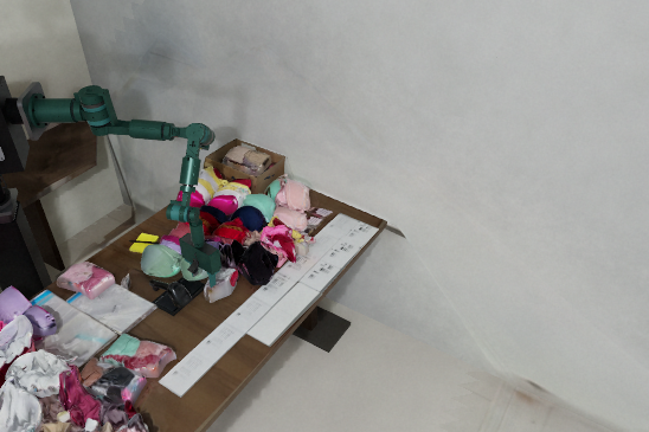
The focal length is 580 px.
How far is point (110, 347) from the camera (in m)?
1.921
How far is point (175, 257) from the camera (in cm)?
223.0
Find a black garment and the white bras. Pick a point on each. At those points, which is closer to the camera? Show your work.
Black garment: pixel (257, 265), depth ≈ 222.5 cm
White bras: pixel (34, 375), depth ≈ 169.3 cm
Comparison: 169.3 < 222.5
Answer: white bras
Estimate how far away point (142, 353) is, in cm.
190.1
